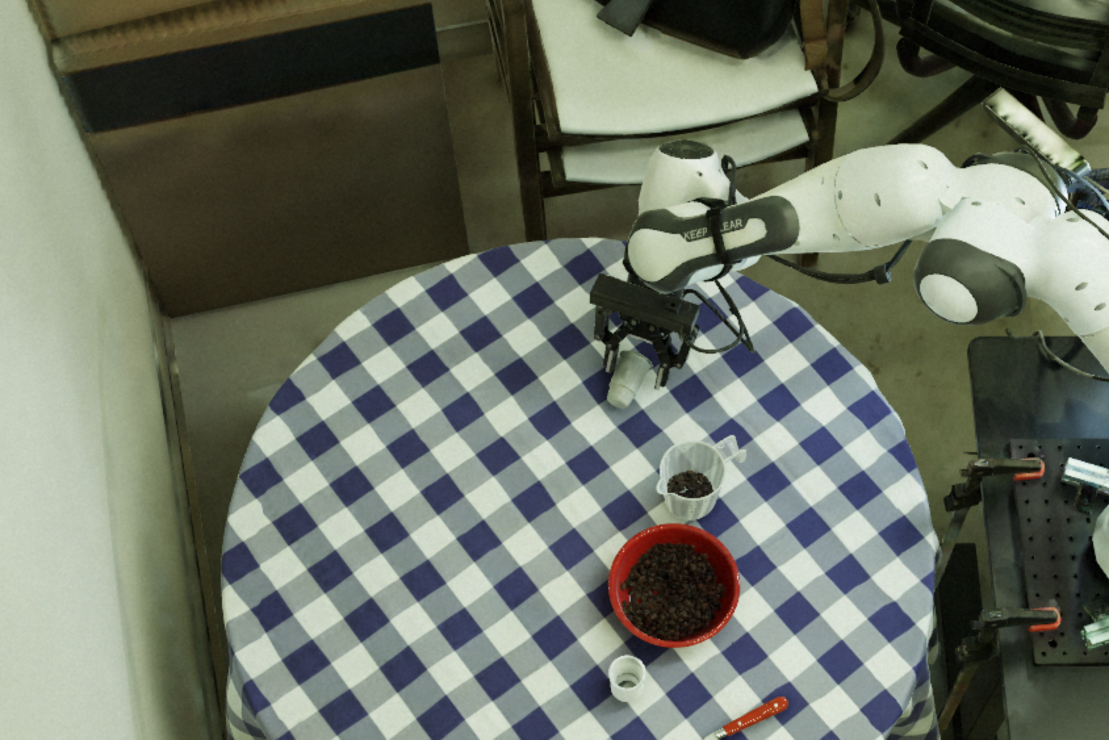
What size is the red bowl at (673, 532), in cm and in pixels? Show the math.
Physical size ≈ 16.2 cm
Edges: (608, 585), (739, 585)
Size in pixels = 739 - 608 = 131 px
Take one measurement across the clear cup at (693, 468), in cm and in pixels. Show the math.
Physical size ≈ 8.5 cm
Edges: (666, 450), (721, 487)
Size in pixels = √((721 - 666)² + (487 - 450)²) = 66 px
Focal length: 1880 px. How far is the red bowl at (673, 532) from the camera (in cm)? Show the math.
Depth = focal length × physical size / size in pixels = 1880 × 16.2 / 131 = 232.5 cm
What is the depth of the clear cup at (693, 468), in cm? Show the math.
Depth = focal length × physical size / size in pixels = 1880 × 8.5 / 66 = 242.1 cm
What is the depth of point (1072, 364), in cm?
250.3
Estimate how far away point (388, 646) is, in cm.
234.0
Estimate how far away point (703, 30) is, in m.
2.949
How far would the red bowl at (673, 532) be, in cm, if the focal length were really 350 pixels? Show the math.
Depth = focal length × physical size / size in pixels = 350 × 16.2 / 131 = 43.3 cm
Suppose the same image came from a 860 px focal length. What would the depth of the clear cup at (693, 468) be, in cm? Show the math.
Depth = focal length × physical size / size in pixels = 860 × 8.5 / 66 = 110.8 cm
